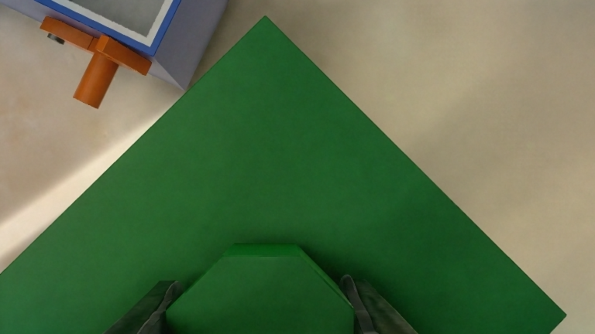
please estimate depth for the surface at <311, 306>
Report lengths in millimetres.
119
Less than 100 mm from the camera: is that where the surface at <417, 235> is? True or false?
false
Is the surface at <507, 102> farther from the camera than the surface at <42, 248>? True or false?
true
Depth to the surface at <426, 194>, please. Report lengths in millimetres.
154
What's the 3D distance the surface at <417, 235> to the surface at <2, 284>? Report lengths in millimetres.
90
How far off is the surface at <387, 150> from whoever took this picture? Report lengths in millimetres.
154
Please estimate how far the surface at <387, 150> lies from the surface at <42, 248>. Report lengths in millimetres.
78
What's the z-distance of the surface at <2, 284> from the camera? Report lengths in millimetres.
151
